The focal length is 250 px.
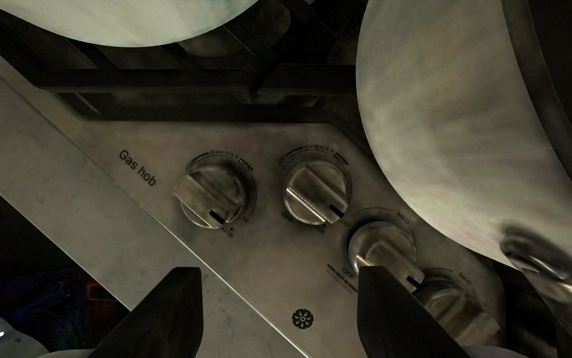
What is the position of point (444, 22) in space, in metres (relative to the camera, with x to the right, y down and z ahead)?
(0.036, -0.035, 0.057)

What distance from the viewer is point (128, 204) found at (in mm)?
202

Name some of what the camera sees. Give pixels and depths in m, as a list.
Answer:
- cast iron grate (300, 79): 0.150 m
- stove knob (320, 181): 0.145 m

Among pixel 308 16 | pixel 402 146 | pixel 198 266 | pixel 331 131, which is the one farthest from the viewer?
pixel 198 266

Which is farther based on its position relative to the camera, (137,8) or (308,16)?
(308,16)

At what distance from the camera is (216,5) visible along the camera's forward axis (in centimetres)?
11.9

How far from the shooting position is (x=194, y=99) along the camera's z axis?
0.218m

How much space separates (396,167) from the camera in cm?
10.9

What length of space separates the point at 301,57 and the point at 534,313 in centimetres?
24.2

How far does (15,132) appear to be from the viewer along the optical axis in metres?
0.201

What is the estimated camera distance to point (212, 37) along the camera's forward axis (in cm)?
21.2

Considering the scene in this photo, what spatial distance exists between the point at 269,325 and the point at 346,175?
13.5 cm

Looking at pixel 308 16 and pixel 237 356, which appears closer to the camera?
pixel 308 16

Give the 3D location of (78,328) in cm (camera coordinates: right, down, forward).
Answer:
(-32.1, 23.1, 39.1)

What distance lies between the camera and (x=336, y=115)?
8.43 inches

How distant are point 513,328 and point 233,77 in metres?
0.275

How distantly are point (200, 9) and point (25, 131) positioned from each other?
0.191m

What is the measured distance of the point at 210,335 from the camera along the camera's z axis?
0.204 m
